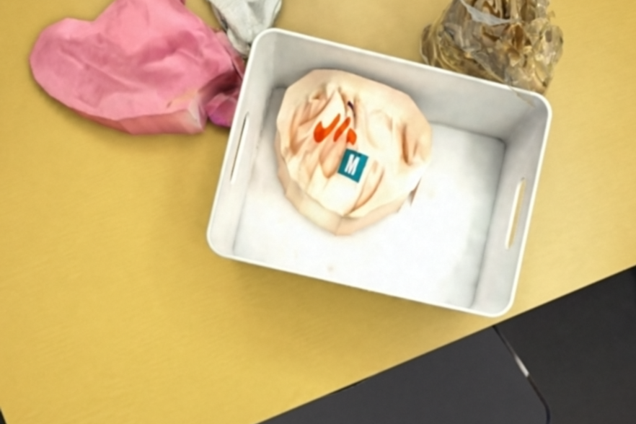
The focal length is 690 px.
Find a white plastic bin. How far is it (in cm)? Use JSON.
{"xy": [490, 142], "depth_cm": 102.1}
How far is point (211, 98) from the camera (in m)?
0.97
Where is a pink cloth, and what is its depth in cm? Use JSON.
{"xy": [192, 60], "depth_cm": 94.1}
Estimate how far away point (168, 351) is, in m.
0.97
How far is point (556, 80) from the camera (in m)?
1.04
